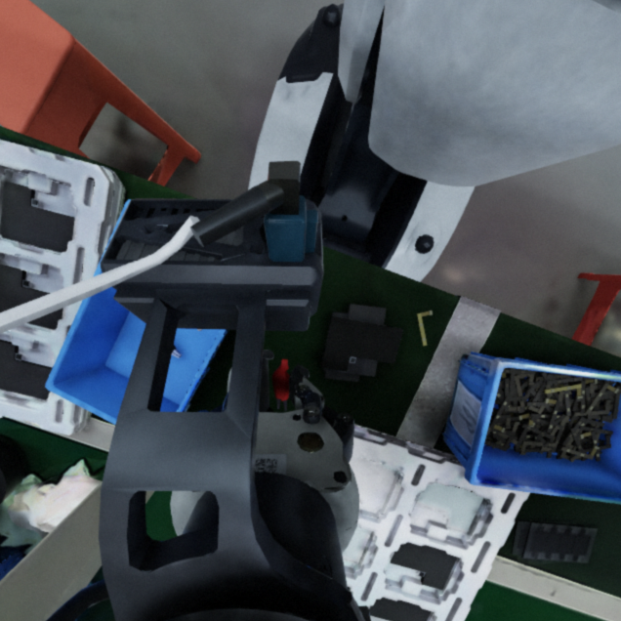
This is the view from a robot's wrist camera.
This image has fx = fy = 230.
Query: Estimate the camera's range to the point at [330, 465]. No need to be exact. Write numbers in words.
Result: Ten centimetres.
Query: Say which is more distant from the camera: the point at [560, 119] or the point at [235, 441].
Result: The point at [560, 119].
Query: Could you estimate how far the point at [62, 406] is from the camera? No need to be exact. Write numbers in words.
Result: Twenty-five centimetres.
Query: Checking: how far is the point at [457, 506] from my camera right now? No need to be exact. Write numbers in words.
Result: Thirty-one centimetres.
Query: Tell me how far into the scene the point at [407, 454] sits, measured from the camera. No need to be exact. Write numbers in words.
Result: Twenty-nine centimetres.
Query: Depth of the point at [534, 534] from the viewer? No need to be exact. Write numbers in words.
Result: Thirty-two centimetres.
Query: Not the pixel distance, the real one: how far is the point at [457, 506] from the point at [534, 534]? No need to be exact. Write numbers in words.
Result: Eleven centimetres.
